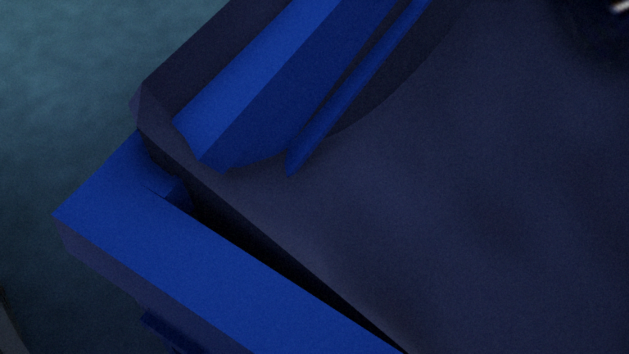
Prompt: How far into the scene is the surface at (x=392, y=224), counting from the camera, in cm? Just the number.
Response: 46.3

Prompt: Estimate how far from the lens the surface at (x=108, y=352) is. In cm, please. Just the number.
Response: 76.0

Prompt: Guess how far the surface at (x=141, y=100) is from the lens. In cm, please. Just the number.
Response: 27.3

